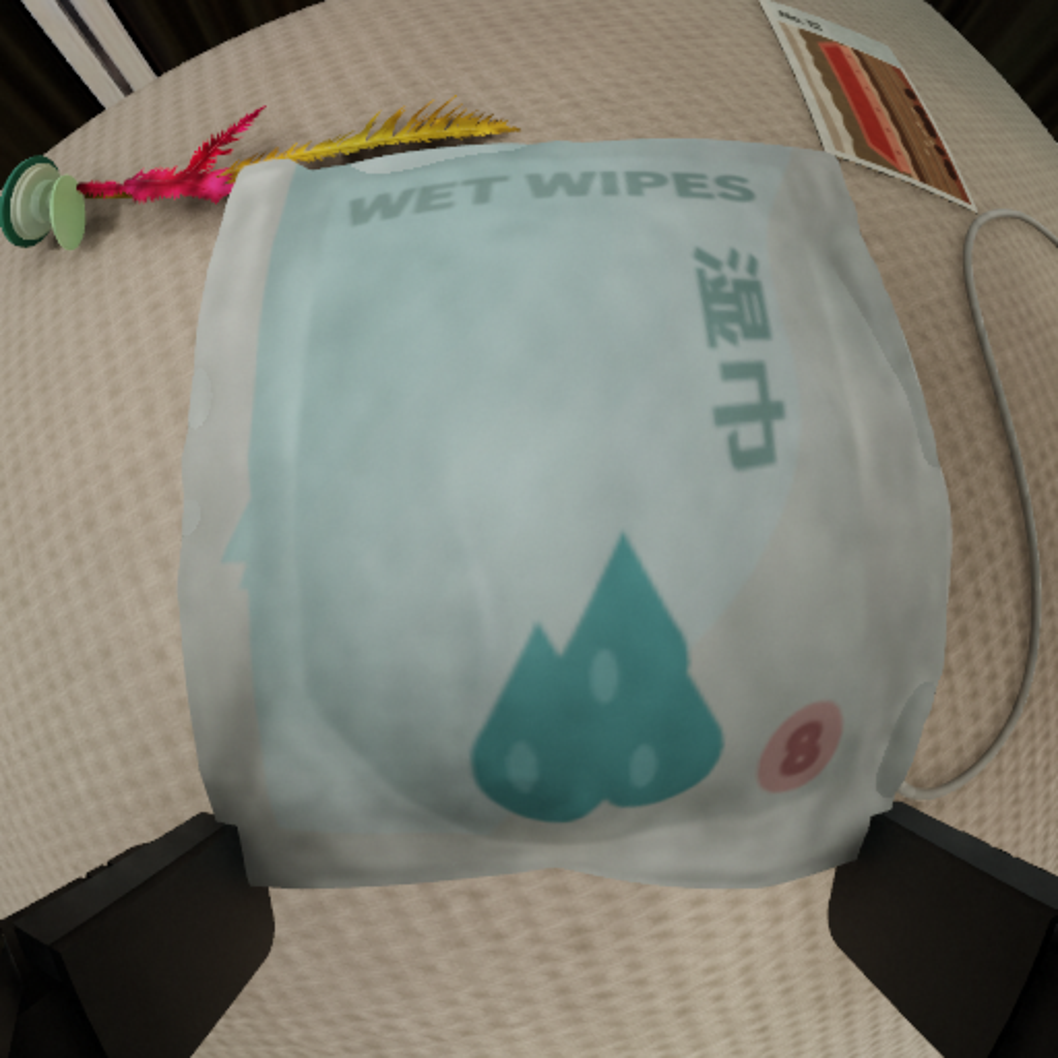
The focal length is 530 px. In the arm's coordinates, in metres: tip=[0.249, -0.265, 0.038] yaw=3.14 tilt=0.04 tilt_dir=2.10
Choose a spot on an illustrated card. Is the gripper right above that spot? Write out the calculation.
Illustrated card: at (854, 104)
Where the gripper would land: (538, 749)
Error right in the picture: about 0.141 m
Error up in the picture: about 0.243 m
Picture right, in the arm's axes = (cos(yaw), sin(yaw)) = (cos(3.14), sin(3.14)) = (-1.000, 0.002)
Picture up, in the arm's axes = (-sin(yaw), cos(yaw)) = (-0.002, -1.000)
Move = error right * picture right + error up * picture up = 0.141 * (-1.000, 0.002) + 0.243 * (-0.002, -1.000) = (-0.141, -0.243) m
Target = tip + move = (0.249, -0.265) + (-0.141, -0.243) = (0.108, -0.508) m
Length of the move = sqrt((-0.141)^2 + (-0.243)^2) = 0.281 m
Lined up (within 0.02 m)? 0.281 >= 0.02, so no
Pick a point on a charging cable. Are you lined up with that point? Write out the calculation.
Charging cable: at (959, 780)
Where the gripper would land: (538, 749)
Error right in the picture: about 0.139 m
Error up in the picture: about -0.029 m
Picture right, in the arm's axes = (cos(yaw), sin(yaw)) = (cos(3.14), sin(3.14)) = (-1.000, 0.002)
Picture up, in the arm's axes = (-sin(yaw), cos(yaw)) = (-0.002, -1.000)
Move = error right * picture right + error up * picture up = 0.139 * (-1.000, 0.002) + (-0.029) * (-0.002, -1.000) = (-0.139, 0.029) m
Target = tip + move = (0.249, -0.265) + (-0.139, 0.029) = (0.110, -0.236) m
Length of the move = sqrt((-0.139)^2 + 0.029^2) = 0.142 m
Lined up (within 0.02 m)? 0.142 >= 0.02, so no
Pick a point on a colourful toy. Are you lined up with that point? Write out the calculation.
Colourful toy: at (40, 211)
Where the gripper would land: (538, 749)
Error right in the picture: about -0.194 m
Error up in the picture: about 0.177 m
Picture right, in the arm's axes = (cos(yaw), sin(yaw)) = (cos(3.14), sin(3.14)) = (-1.000, 0.002)
Picture up, in the arm's axes = (-sin(yaw), cos(yaw)) = (-0.002, -1.000)
Move = error right * picture right + error up * picture up = -0.194 * (-1.000, 0.002) + 0.177 * (-0.002, -1.000) = (0.194, -0.177) m
Target = tip + move = (0.249, -0.265) + (0.194, -0.177) = (0.443, -0.442) m
Length of the move = sqrt(0.194^2 + (-0.177)^2) = 0.263 m
Lined up (within 0.02 m)? 0.263 >= 0.02, so no
